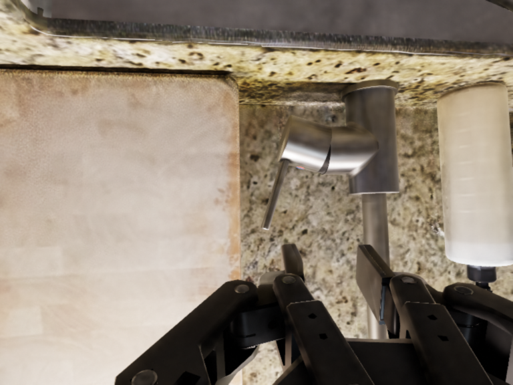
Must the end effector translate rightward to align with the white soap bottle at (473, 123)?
yes
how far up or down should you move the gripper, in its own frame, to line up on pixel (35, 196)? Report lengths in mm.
15 up
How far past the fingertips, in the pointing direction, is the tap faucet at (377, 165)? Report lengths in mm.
136
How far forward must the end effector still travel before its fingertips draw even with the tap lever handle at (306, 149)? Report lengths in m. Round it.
0.13
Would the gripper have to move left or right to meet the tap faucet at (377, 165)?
right
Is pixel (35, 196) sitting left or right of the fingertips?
left
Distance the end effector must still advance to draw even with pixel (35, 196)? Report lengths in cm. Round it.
7
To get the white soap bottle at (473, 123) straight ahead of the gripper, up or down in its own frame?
up
